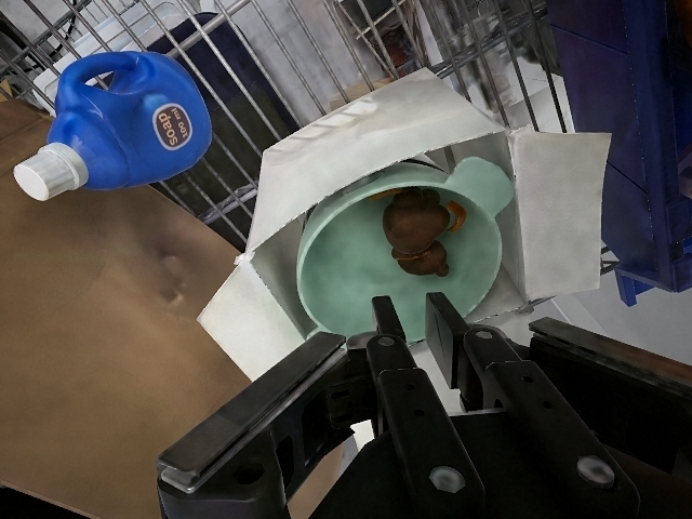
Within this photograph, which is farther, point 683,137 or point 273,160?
point 683,137

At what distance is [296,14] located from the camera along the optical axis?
0.276 meters

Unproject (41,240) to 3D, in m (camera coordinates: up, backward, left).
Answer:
(0.011, -0.242, 0.177)

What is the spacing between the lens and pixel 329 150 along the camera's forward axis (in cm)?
24.9

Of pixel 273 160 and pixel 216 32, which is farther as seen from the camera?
pixel 216 32

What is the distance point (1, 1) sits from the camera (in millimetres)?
839

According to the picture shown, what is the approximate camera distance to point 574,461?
0.073 m

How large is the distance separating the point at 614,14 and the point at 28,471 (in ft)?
1.177

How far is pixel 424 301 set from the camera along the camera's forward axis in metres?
0.290

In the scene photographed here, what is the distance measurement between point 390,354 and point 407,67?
65.1 centimetres

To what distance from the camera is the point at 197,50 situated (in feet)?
1.954

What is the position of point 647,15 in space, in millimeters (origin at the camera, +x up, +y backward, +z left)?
(101, -173, -125)

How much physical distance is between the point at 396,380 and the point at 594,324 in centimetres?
108.6

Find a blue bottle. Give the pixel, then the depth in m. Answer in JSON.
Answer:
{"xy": [154, 140], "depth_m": 0.245}

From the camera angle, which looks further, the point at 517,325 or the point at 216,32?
the point at 216,32

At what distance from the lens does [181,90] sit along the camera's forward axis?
266 millimetres

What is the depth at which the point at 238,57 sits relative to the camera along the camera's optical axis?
0.605 meters

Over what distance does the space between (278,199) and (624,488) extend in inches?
8.12
